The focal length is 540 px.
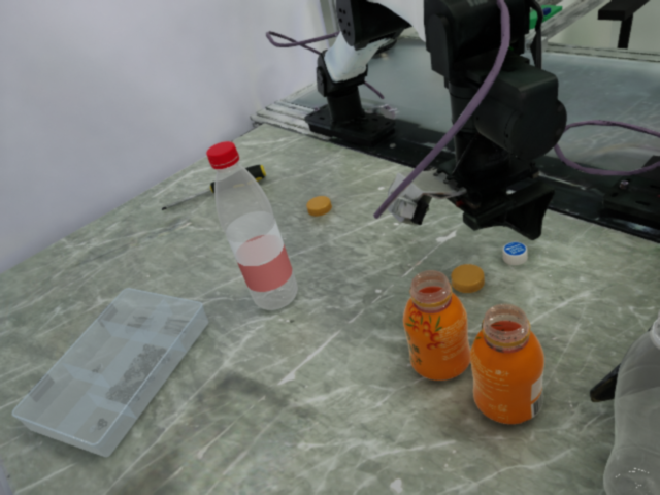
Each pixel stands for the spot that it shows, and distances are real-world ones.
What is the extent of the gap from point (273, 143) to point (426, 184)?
597 mm

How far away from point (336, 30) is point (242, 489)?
1071 millimetres

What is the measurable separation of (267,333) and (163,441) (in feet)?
0.566

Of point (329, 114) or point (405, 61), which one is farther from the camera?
point (405, 61)

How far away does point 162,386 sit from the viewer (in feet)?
2.114

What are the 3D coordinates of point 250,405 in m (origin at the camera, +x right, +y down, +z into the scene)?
(-0.088, 0.175, 0.593)

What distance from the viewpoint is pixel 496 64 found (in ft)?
1.479

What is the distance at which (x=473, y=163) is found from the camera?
0.557 m

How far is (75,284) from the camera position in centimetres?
85.8

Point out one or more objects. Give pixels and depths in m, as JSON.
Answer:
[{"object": "red bottle cap", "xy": [220, 153], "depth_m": 0.579}, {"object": "clear plastic case", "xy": [138, 362], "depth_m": 0.639}, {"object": "translucent bottle", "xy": [257, 235], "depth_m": 0.627}]

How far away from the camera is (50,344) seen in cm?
75.2

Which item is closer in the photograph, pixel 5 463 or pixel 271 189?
pixel 5 463

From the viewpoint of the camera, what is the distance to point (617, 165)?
31.03 inches

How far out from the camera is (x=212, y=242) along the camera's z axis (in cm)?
86.5

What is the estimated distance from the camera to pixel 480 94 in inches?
17.86

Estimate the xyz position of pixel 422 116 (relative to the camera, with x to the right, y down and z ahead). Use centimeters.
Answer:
(18.1, -25.9, 105.4)

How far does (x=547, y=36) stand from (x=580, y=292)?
0.840 m

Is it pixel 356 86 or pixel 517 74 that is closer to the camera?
pixel 517 74
